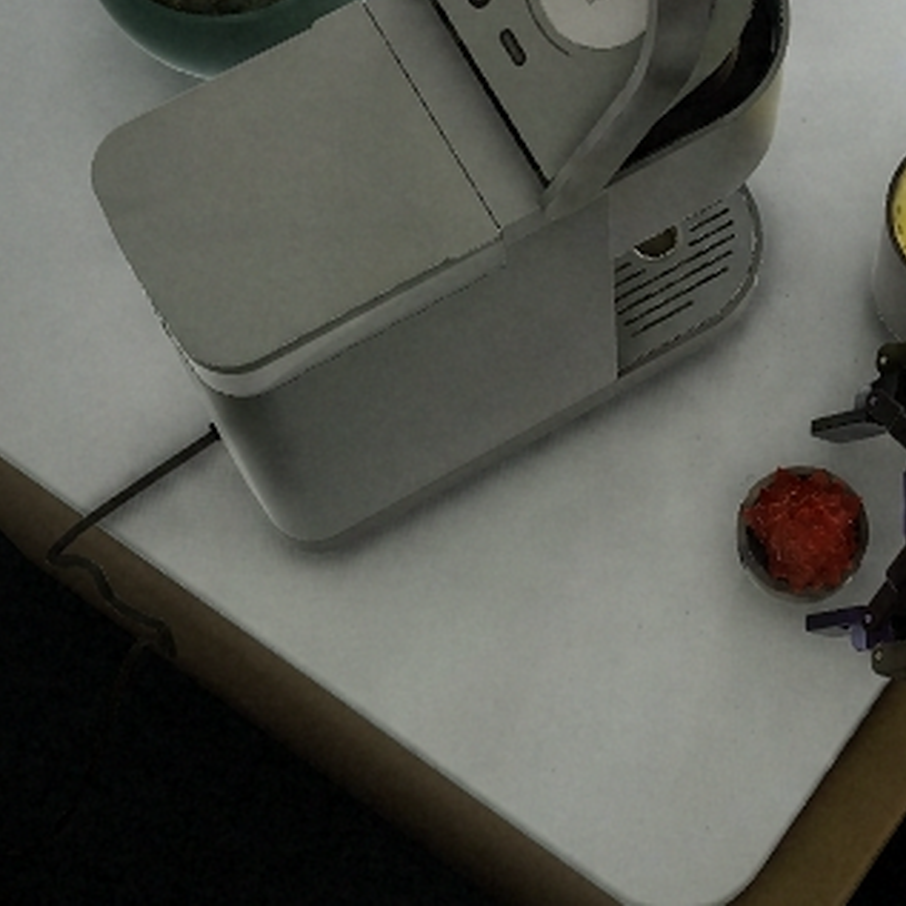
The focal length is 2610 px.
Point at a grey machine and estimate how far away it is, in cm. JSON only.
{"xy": [358, 341], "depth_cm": 100.2}
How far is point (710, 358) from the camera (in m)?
1.277
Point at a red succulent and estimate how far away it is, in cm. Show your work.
Location: (807, 513)
Edge pixels: (801, 465), (801, 605)
Apparent size = 605 − 465 = 140 px
Real size ≈ 6.4 cm
Distance from the camera = focal length × real size ÷ apparent size = 2610 × 6.4 ÷ 140 = 119.3 cm
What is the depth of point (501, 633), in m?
1.225
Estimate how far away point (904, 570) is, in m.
1.142
